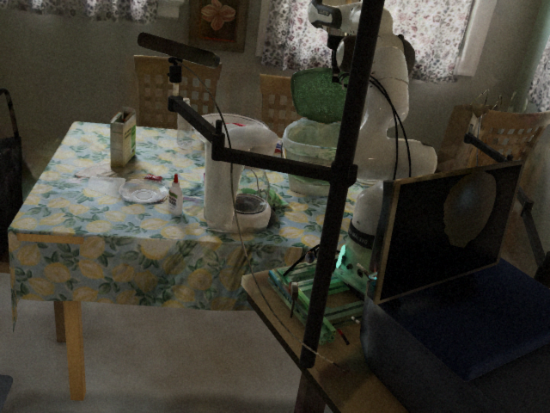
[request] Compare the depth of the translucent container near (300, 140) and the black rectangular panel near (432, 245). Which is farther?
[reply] the translucent container
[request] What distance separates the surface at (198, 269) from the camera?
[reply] 1.94 m
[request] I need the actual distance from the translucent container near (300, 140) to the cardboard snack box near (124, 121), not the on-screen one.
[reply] 0.66 m
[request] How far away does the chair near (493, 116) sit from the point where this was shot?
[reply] 2.79 m
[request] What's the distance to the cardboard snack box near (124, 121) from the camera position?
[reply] 2.20 m
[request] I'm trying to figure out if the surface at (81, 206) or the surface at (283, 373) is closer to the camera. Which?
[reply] the surface at (81, 206)
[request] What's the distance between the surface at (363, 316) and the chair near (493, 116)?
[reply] 1.76 m
